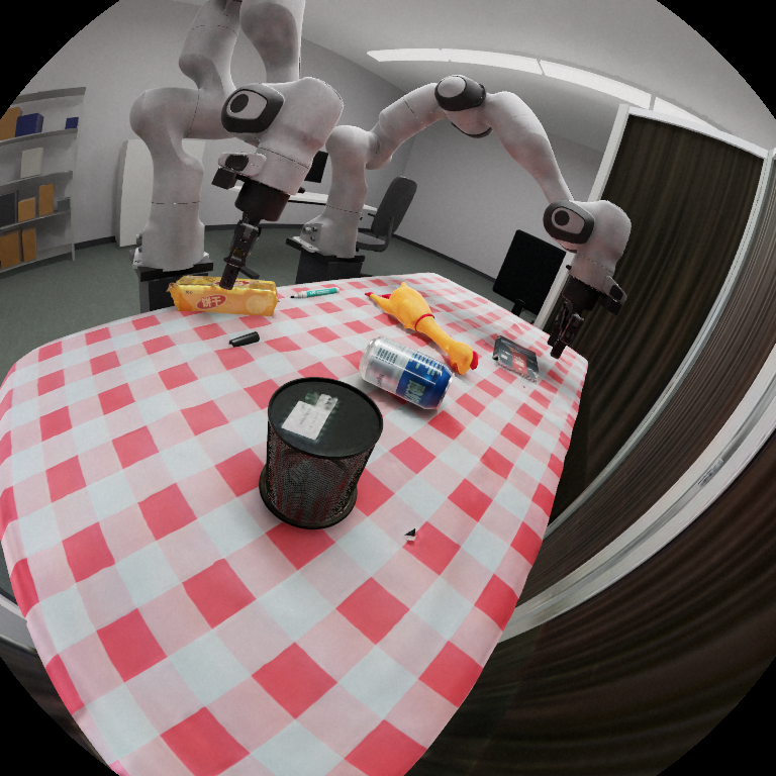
the gold biscuit package distance from lens: 17 in.
width (the black mesh pen holder): 3 in.
the dark flat box at [506, 357] compared to the black mesh pen holder, nearer: The black mesh pen holder.
direct distance the dark flat box at [506, 357]–the black mesh pen holder at [308, 478]: 21 in.
